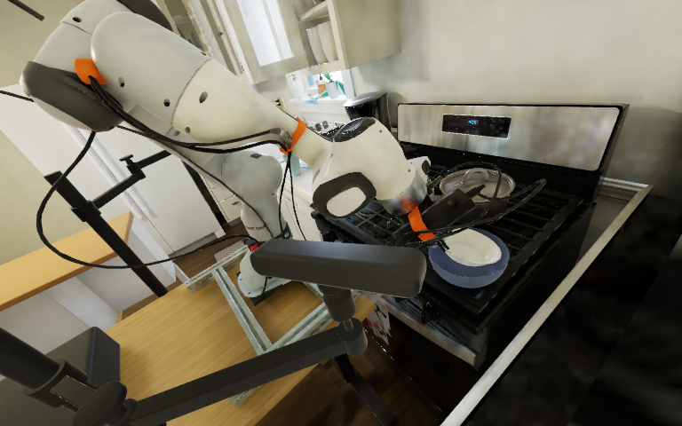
which of the stove grate at (x=478, y=303) and the glass cupboard door at (x=274, y=51) does the camera see from farther away
The glass cupboard door.
Does the spot at pixel (x=43, y=283) sit beyond the 47 centimeters mark from the camera?
Yep.
How far does the camera sit from the spot at pixel (x=555, y=49)?
76.0 centimeters.
what depth is the spot at pixel (x=540, y=270) at
67.4 centimeters.
Which sits in front relative to the camera, the spot at pixel (x=611, y=256) or the spot at pixel (x=392, y=32)?
The spot at pixel (x=611, y=256).
